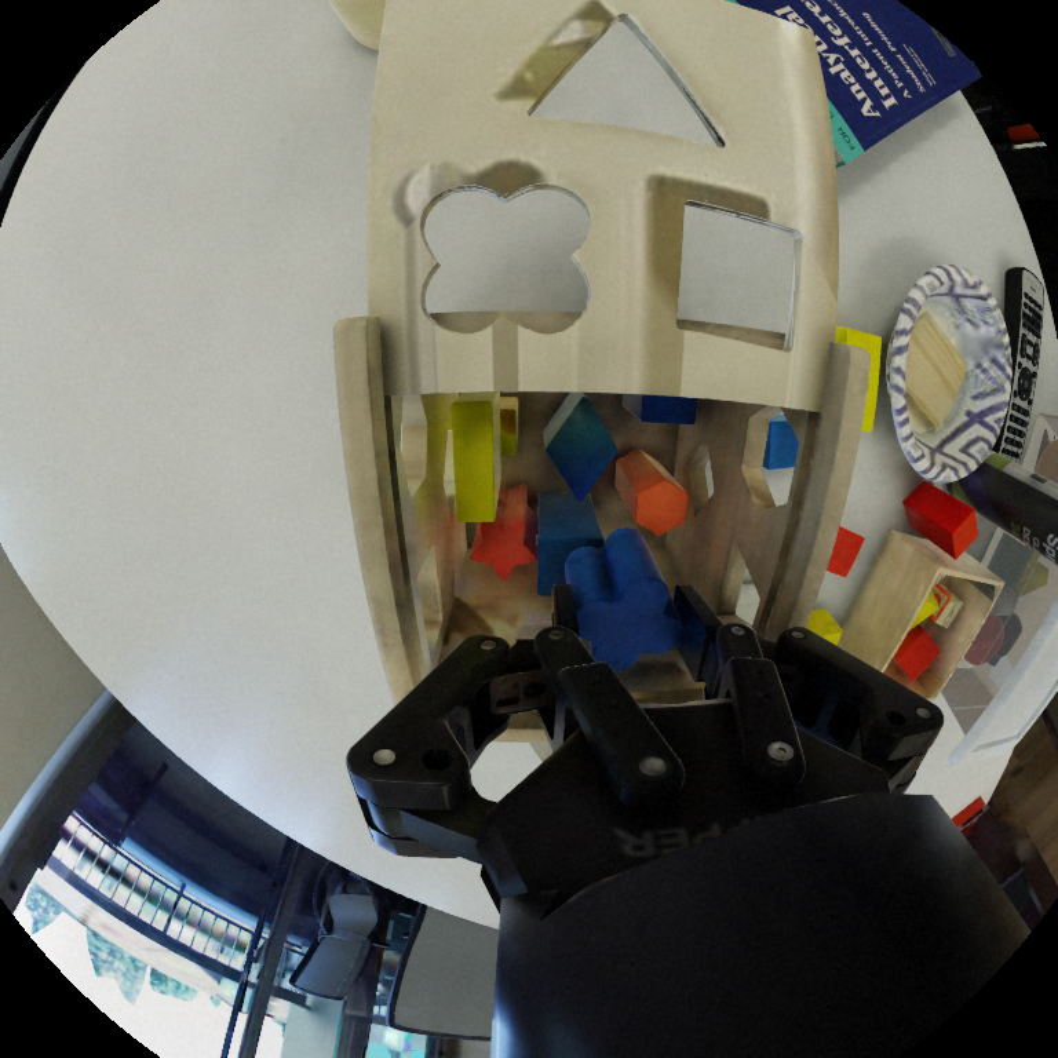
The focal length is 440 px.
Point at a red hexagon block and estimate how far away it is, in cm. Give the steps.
Location: (663, 514)
Opposite edges: (626, 504), (673, 478)
Size in pixels = √((673 - 626)² + (504 - 478)²) = 54 px
Physical size ≈ 2.6 cm
Depth = focal length · physical size / size in pixels = 440 · 2.6 / 54 = 21.2 cm
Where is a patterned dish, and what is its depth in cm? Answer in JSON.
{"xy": [963, 298], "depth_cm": 16.7}
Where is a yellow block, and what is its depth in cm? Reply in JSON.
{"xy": [478, 430], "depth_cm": 14.6}
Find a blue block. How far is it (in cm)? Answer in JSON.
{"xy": [616, 591], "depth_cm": 15.1}
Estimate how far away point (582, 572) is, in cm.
16.6
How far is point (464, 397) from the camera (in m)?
0.151
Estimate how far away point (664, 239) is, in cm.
8.9
